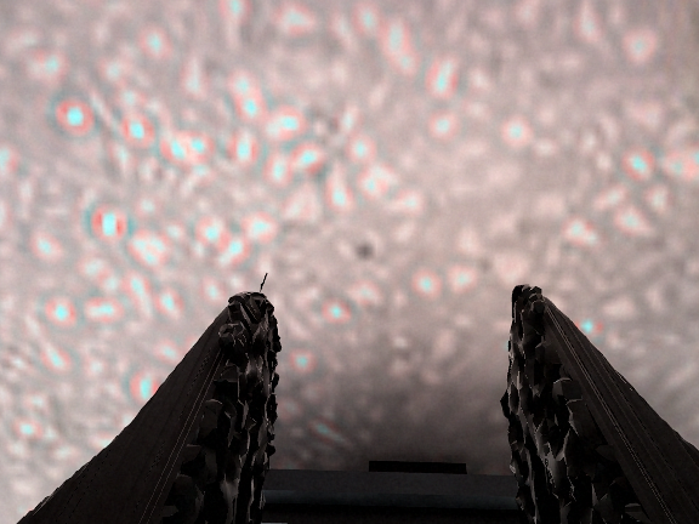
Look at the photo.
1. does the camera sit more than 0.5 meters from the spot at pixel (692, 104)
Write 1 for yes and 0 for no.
0
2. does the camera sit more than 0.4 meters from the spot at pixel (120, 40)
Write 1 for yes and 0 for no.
0
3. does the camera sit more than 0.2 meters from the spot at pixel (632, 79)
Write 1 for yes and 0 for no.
1
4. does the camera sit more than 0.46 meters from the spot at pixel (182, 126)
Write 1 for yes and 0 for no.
0
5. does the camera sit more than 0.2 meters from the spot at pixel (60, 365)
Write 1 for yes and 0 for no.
1
